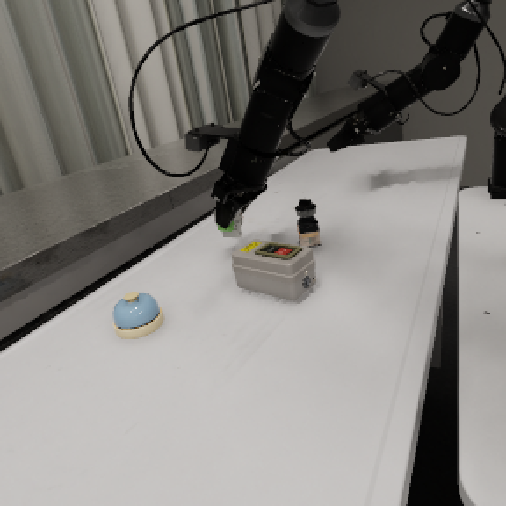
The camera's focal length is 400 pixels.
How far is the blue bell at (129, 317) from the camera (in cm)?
46.7
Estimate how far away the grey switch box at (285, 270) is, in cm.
49.9
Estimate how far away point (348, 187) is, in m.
0.874
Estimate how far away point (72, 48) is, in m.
1.295
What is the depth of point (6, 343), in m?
0.513
